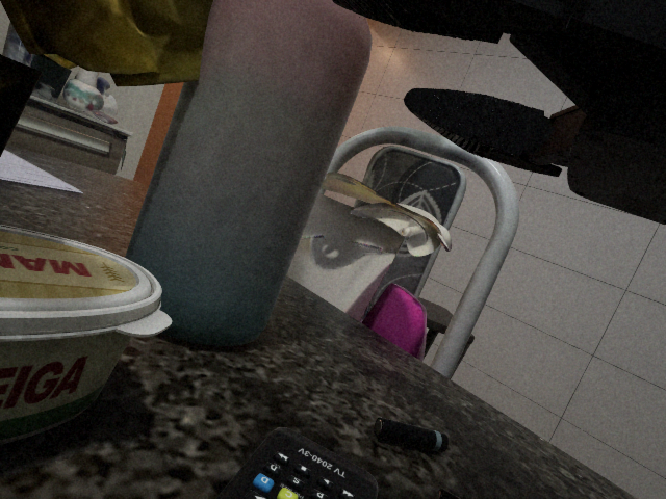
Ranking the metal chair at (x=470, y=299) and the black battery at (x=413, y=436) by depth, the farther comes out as the metal chair.
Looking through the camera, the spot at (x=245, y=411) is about 7.7 inches away.
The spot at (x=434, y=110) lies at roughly 9.4 inches from the camera.
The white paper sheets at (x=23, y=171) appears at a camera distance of 18.9 inches.
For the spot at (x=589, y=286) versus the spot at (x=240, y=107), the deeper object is the spot at (x=589, y=286).
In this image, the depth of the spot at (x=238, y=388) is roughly 8.4 inches.
